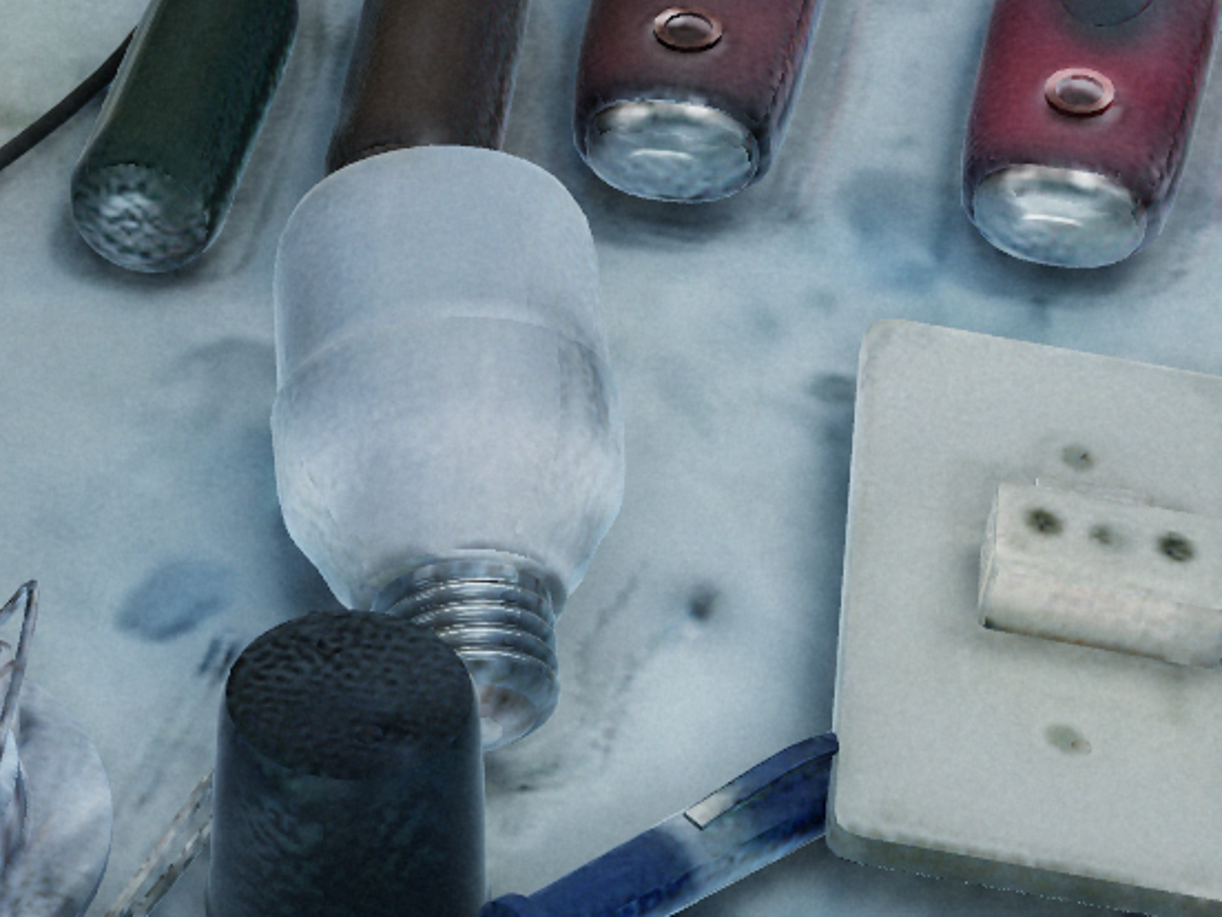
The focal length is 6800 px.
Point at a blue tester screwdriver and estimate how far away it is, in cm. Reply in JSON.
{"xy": [702, 833], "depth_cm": 92.0}
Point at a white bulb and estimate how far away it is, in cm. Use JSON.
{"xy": [430, 348], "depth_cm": 94.4}
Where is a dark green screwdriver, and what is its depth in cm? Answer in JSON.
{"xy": [162, 116], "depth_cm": 102.8}
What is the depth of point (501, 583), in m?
0.939
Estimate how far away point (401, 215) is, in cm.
95.9
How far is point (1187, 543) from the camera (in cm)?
95.8
